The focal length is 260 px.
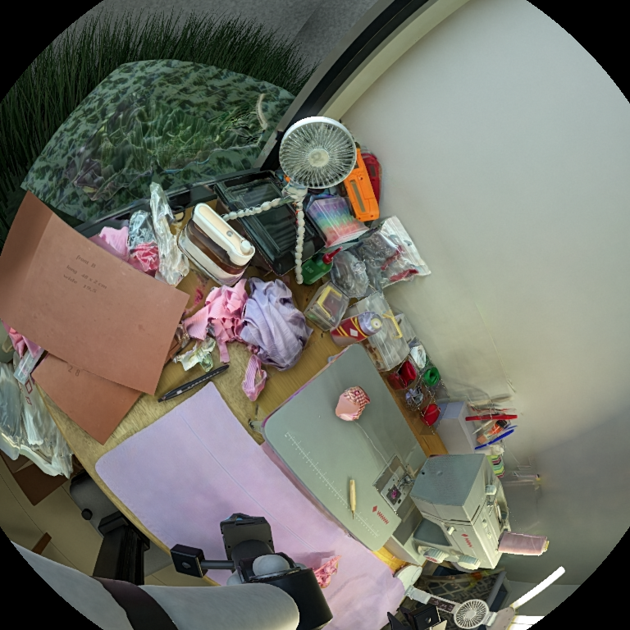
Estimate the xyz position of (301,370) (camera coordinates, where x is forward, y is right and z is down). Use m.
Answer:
(0.516, -0.027, 0.111)

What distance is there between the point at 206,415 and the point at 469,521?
0.471m

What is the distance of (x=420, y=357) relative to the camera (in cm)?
67.2

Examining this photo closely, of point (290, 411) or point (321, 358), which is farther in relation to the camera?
point (321, 358)

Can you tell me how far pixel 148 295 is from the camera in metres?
0.344

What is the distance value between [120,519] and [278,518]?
0.653 m

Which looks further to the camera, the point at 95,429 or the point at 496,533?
the point at 496,533

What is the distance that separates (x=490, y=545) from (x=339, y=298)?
2.096ft

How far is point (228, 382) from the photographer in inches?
16.93

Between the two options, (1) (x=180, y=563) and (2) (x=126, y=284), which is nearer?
(1) (x=180, y=563)

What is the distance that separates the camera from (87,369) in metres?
0.273

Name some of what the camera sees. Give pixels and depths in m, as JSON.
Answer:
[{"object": "grey extension table", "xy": [330, 467], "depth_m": 0.385}, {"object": "white tripod fan", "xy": [313, 155], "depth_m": 0.345}, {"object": "rainbow box", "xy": [331, 210], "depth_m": 0.518}, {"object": "small clear box", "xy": [324, 308], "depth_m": 0.531}, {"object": "grey sewing machine", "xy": [431, 528], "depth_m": 0.418}]

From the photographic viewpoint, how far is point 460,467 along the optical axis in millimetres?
340

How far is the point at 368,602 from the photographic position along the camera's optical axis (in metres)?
0.378

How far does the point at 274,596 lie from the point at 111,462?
1.135ft

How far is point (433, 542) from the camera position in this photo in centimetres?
37.8

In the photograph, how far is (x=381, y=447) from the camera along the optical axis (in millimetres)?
456

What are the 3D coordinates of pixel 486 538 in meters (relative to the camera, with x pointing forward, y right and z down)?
(0.283, 0.321, 0.418)
